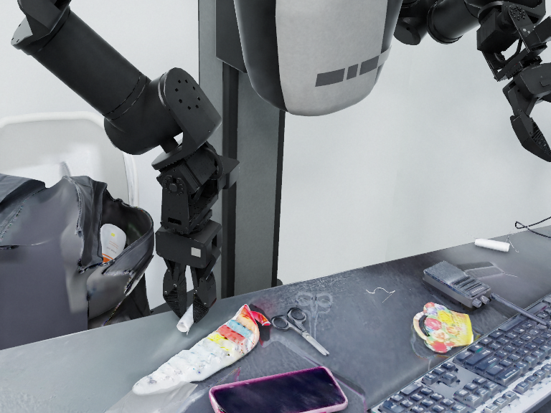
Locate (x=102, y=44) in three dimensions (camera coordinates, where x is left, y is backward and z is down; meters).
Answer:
(0.214, -1.117, -0.200)

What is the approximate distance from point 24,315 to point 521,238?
0.868 metres

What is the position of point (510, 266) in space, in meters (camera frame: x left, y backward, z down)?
(-0.400, -1.542, 0.102)

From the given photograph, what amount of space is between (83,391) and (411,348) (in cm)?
48.5

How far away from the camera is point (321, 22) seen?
53.41 inches

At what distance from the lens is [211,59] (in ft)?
5.365

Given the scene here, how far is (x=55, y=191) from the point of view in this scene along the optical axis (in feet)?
5.364

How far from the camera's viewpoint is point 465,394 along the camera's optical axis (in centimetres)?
123.3

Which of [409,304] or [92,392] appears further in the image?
[409,304]

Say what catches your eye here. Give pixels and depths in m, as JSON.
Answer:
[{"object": "flowery yellow cutout", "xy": [436, 321], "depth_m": 1.412}, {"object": "black handled scissors", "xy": [302, 328], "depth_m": 1.378}, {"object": "white thread spool", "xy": [185, 327], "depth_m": 1.352}]

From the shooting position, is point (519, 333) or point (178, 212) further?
point (519, 333)

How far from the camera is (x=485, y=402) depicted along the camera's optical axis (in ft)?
4.011

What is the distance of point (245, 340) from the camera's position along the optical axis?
1331mm

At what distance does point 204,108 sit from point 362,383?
457 millimetres

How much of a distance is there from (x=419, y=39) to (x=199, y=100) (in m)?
0.757

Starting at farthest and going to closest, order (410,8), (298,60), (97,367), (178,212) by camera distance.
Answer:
(410,8), (298,60), (97,367), (178,212)

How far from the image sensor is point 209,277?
1.311 m

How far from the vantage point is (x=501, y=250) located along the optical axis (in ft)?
5.161
